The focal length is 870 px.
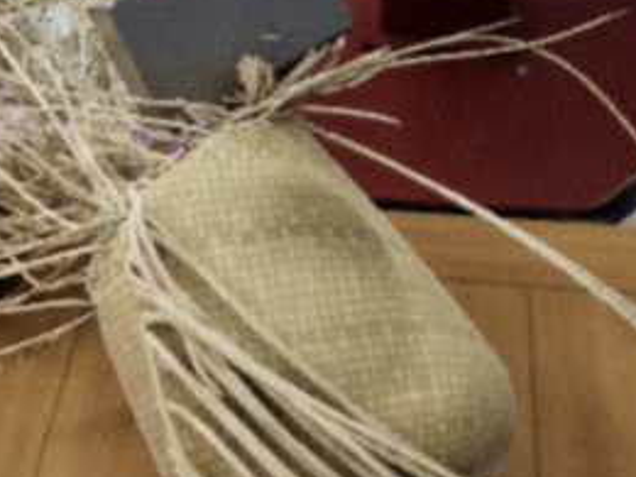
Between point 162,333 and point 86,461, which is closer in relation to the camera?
point 162,333

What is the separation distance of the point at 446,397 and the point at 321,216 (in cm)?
11.0

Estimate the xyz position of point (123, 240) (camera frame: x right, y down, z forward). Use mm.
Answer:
(-97, 1, 429)

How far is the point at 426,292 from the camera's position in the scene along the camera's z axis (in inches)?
18.32

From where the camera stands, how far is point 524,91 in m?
0.93

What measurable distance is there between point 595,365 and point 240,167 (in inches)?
13.29

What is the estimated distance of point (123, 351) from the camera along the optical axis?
1.440 feet

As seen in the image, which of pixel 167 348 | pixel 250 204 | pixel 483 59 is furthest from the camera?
pixel 483 59

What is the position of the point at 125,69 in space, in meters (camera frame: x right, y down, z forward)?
(-0.116, -0.102, 0.515)

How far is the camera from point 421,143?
2.932 feet

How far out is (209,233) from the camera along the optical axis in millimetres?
430

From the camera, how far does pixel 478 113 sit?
0.91 metres

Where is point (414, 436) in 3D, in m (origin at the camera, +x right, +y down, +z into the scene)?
(0.046, 0.096, 0.429)

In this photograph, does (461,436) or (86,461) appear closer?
(461,436)

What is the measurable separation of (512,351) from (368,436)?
275 mm

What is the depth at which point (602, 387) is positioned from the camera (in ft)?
2.09

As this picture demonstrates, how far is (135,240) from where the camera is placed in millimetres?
413

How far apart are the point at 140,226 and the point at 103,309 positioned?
2.34 inches

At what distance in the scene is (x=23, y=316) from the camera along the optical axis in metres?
0.68

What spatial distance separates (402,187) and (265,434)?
487 mm

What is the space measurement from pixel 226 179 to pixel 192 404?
11.3 cm

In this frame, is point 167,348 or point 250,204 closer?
point 167,348

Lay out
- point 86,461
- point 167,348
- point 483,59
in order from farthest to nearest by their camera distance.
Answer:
1. point 483,59
2. point 86,461
3. point 167,348
